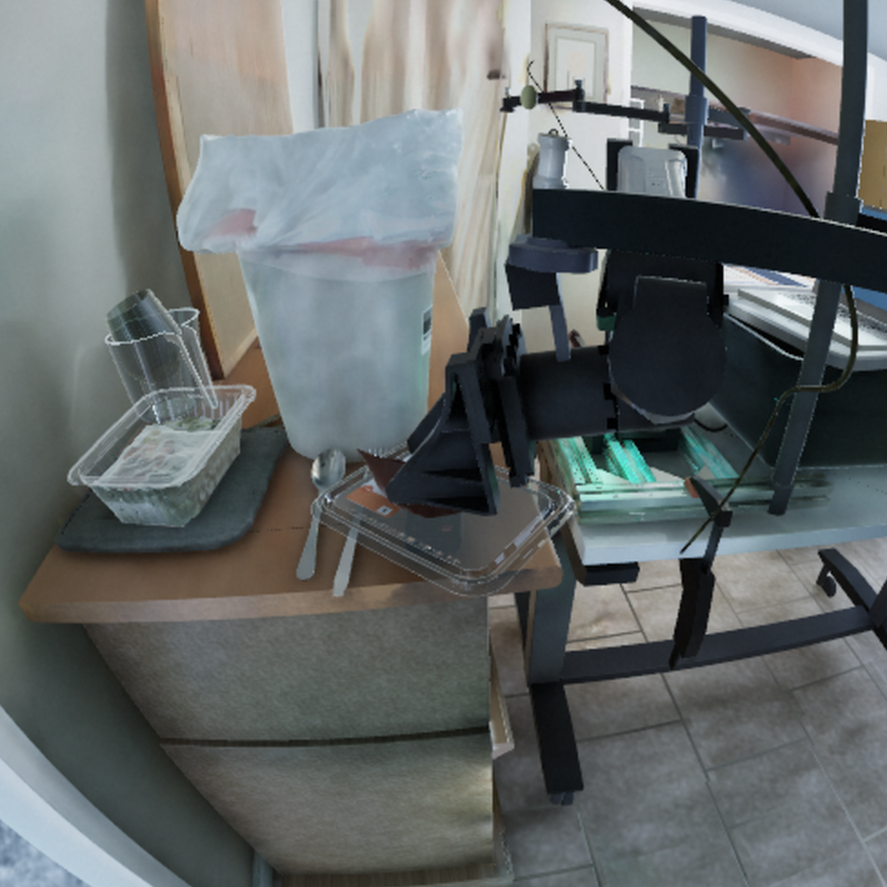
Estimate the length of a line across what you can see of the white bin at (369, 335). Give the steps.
Real size ≈ 16.4 cm
Edges: (265, 358), (428, 367)
Size in pixels = √((428 - 265)² + (367 - 358)²) = 163 px
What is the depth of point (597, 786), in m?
1.063
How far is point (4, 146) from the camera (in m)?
0.322
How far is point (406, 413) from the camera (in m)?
0.548
